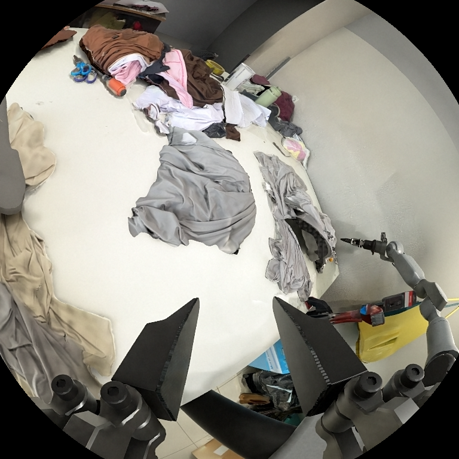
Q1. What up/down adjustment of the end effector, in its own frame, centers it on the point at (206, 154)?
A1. 15.6 cm up

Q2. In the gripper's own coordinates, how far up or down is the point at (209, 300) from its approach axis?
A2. 14.5 cm down

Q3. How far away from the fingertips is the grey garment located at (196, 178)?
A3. 31.2 cm

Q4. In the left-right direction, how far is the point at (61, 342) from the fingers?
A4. 24.6 cm to the left

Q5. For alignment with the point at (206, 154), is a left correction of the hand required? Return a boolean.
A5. true

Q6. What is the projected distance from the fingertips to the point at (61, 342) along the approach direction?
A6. 3.5 cm

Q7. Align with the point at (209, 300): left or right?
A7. left

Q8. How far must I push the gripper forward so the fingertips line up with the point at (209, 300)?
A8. 24.3 cm

